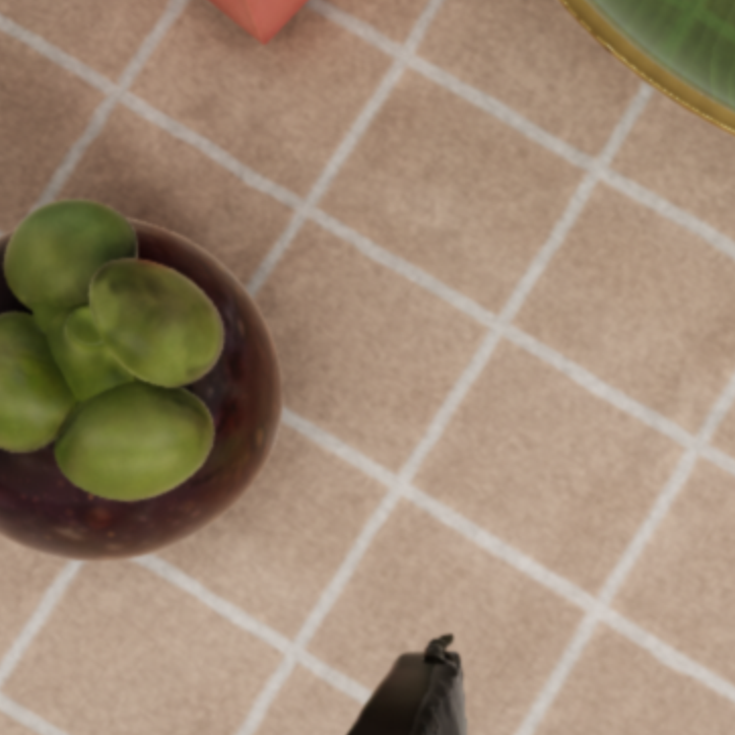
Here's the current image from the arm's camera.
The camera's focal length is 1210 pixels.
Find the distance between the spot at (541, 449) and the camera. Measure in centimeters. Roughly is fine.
25 centimeters

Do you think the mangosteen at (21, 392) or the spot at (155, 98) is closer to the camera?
The mangosteen at (21, 392)

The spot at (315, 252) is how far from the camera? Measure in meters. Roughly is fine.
0.26 meters

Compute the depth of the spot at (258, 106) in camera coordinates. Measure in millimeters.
265 millimeters

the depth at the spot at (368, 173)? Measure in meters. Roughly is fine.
0.26 meters

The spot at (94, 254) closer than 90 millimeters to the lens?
No

